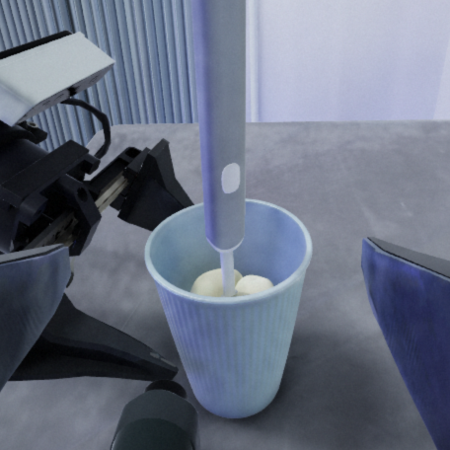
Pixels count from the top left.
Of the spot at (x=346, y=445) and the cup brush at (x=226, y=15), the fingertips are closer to the cup brush at (x=226, y=15).
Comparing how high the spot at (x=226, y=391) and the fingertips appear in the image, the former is lower.
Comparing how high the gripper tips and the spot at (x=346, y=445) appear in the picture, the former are higher.
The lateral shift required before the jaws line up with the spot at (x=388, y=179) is 0.167 m right.
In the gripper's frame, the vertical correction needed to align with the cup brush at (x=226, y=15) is 0.066 m up.
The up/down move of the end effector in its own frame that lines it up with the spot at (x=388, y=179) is 0.106 m down.
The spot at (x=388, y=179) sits 0.482 m from the camera.
